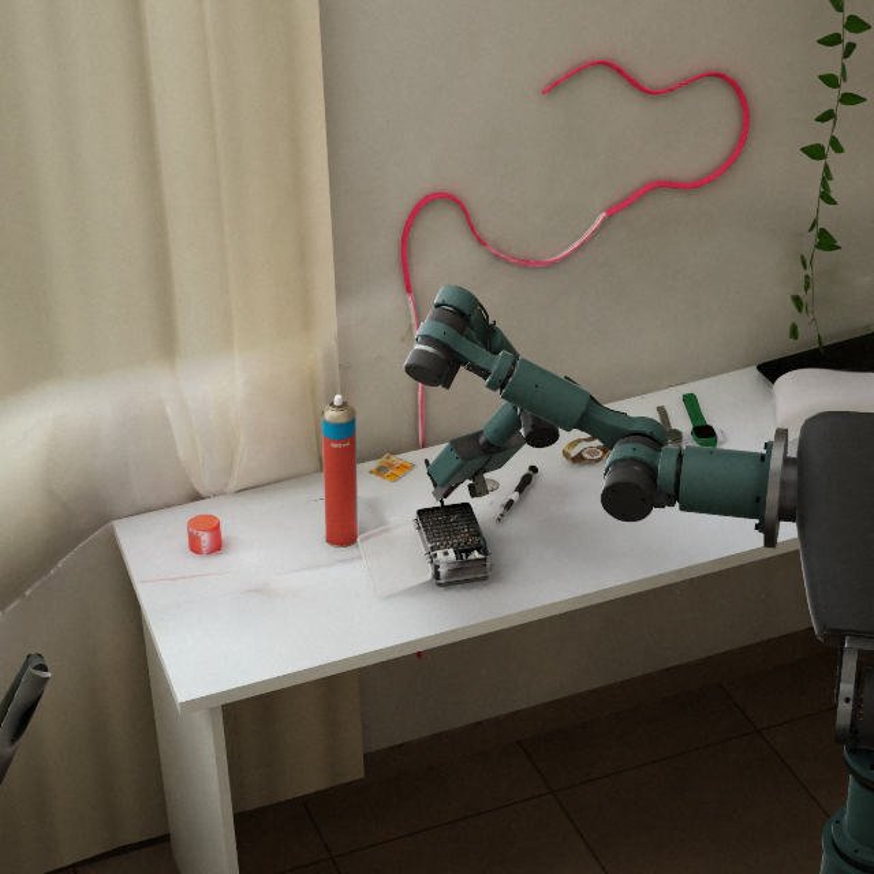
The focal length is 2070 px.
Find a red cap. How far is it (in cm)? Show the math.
Position in the image: (205, 538)
Opposite edges: (204, 515), (204, 554)
Apparent size = 554 - 515 = 39 px
True size ≈ 6.5 cm
Depth = focal length * true size / apparent size = 2070 * 6.5 / 39 = 345.0 cm
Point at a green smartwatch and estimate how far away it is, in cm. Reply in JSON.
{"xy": [701, 430], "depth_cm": 363.9}
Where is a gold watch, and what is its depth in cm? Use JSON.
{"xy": [582, 458], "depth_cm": 358.5}
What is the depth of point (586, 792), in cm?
398.0
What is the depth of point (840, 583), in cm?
273.5
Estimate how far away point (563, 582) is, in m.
3.297
